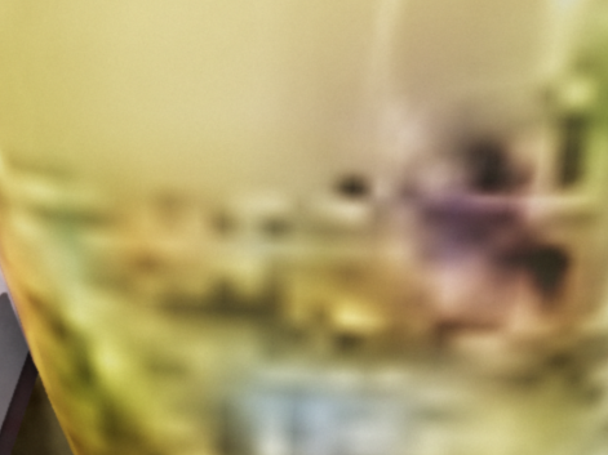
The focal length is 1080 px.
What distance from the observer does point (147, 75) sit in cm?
7.7

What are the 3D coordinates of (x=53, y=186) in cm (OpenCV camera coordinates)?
(-1.9, -0.3, 8.4)

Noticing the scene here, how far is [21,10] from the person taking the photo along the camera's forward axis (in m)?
0.075

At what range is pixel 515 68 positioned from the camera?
77 millimetres

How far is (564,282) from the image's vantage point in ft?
0.280

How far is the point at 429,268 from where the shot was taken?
0.085 m

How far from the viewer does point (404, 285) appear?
8.6cm

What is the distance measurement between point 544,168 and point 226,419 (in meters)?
0.035

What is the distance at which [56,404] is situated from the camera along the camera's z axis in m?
0.100

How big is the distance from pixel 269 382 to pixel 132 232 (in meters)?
0.018

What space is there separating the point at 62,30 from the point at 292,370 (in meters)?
0.034

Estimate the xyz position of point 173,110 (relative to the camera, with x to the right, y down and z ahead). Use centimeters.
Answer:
(-0.9, -0.8, 7.9)

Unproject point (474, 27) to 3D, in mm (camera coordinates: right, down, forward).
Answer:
(12, -14, 74)

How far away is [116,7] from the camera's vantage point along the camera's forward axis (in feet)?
0.242

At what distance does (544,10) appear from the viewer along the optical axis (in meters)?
0.074

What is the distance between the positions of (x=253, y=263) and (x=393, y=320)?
1.2 cm

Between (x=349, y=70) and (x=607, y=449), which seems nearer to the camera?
(x=349, y=70)
